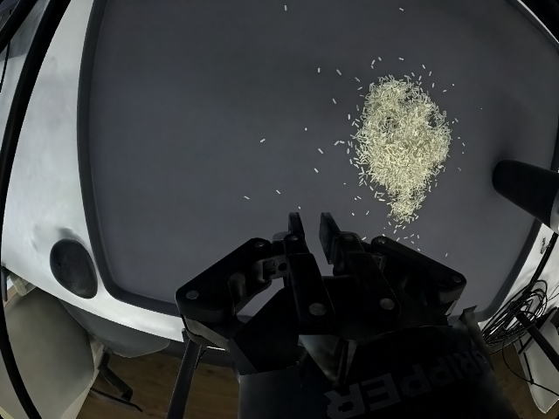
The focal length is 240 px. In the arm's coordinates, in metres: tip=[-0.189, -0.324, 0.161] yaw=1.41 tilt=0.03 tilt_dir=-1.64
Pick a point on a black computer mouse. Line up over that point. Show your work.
Black computer mouse: pixel (76, 269)
Spot straight below the gripper: (298, 184)
Error right in the picture ≈ -0.353 m
Error up in the picture ≈ -0.127 m
Picture right, in the arm's axes = (cos(yaw), sin(yaw)) = (cos(1.41), sin(1.41)) = (0.160, 0.987)
Picture up, in the arm's axes = (-sin(yaw), cos(yaw)) = (-0.987, 0.160)
Move = error right × picture right + error up × picture up = -0.353 × (0.160, 0.987) + (-0.127) × (-0.987, 0.160) = (0.069, -0.369) m
New position = tip + move = (-0.189, -0.324) + (0.069, -0.369) = (-0.120, -0.693) m
Length of the move = √(0.069² + (-0.369)²) = 0.375 m
Lined up to begin with (within 0.02 m)? 0.375 ≥ 0.02, so no
